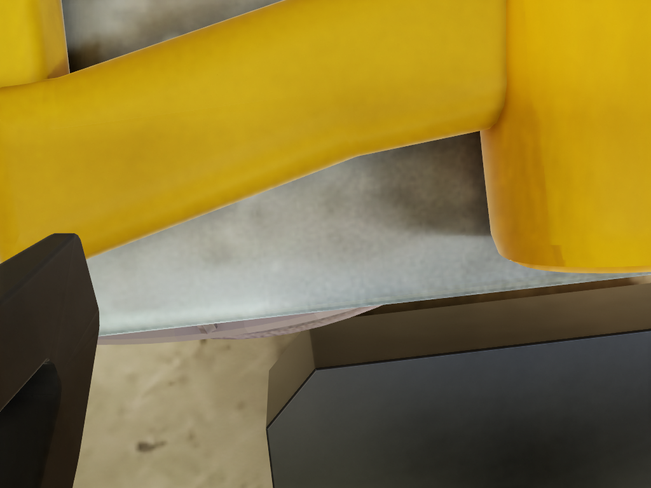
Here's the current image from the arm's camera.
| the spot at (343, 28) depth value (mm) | 169 |
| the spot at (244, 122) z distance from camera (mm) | 172 |
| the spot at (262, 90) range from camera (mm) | 171 |
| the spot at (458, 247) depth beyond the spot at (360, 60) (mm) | 52 |
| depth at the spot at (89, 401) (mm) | 1082 |
